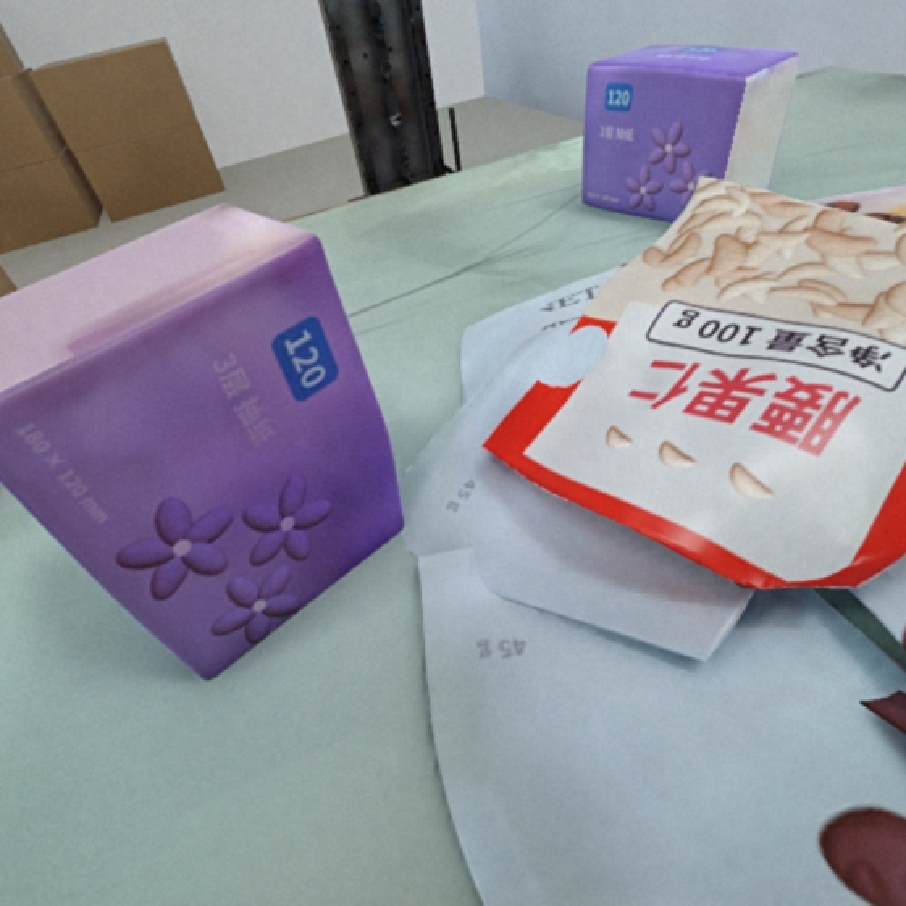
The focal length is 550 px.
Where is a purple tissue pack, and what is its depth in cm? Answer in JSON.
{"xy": [213, 443], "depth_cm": 15.9}
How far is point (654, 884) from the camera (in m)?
0.130
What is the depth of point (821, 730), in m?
0.146
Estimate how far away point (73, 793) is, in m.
0.177
